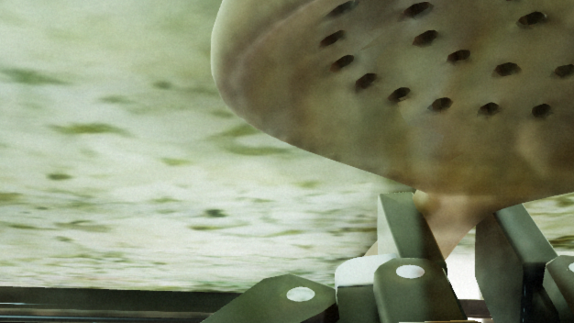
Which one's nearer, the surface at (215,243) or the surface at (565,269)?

surface at (565,269)

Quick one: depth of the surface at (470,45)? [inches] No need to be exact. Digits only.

4

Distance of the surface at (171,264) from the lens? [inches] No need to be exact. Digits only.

11

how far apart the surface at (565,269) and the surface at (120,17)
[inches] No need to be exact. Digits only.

3

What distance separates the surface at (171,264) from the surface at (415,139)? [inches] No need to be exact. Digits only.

7

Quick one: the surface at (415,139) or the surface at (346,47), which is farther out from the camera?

surface at (415,139)

